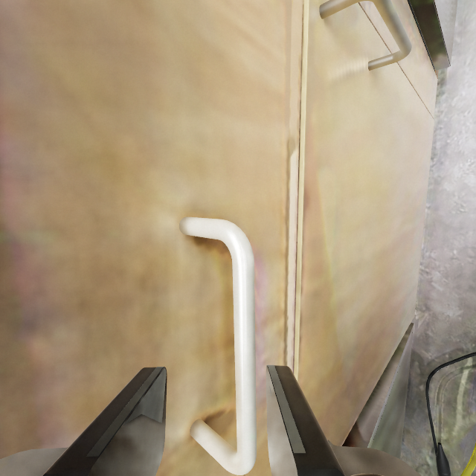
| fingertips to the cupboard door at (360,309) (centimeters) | 29 |
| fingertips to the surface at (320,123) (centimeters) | 19 |
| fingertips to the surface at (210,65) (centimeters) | 13 |
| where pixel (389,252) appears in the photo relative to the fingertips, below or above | above |
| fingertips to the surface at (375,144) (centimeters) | 31 |
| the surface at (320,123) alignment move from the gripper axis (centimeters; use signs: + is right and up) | (7, 14) |
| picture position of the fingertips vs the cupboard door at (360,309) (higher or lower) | lower |
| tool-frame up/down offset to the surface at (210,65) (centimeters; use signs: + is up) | 12 |
